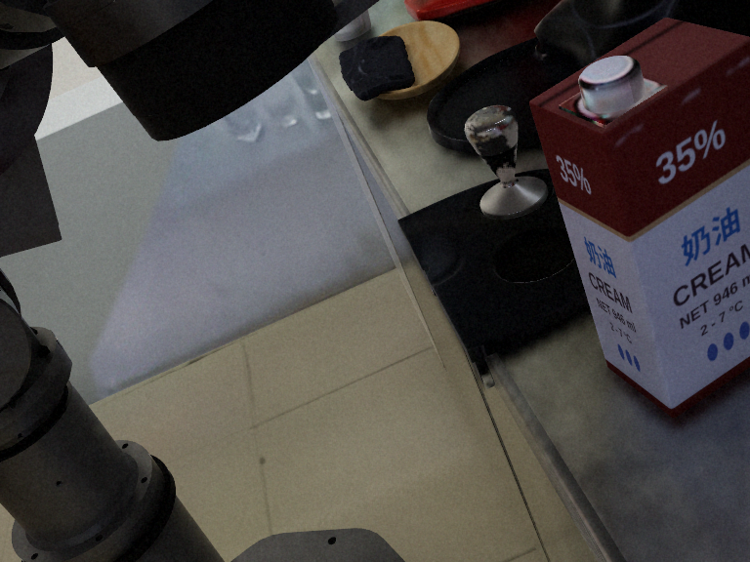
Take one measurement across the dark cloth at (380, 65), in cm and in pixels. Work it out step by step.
Actual span: about 8.4 cm
Edge pixels: (342, 77), (408, 57)
Span in pixels = sqrt((408 - 342)^2 + (77 - 57)^2) = 69 px
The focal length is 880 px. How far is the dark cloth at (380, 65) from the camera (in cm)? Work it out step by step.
Distance = focal length * actual span / span in pixels = 880 * 8.4 / 69 = 107.1 cm
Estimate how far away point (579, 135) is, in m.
0.416
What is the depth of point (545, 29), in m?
0.925
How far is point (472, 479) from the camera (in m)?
1.596
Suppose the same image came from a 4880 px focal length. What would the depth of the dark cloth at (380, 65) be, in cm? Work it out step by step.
Distance = focal length * actual span / span in pixels = 4880 * 8.4 / 69 = 594.1 cm
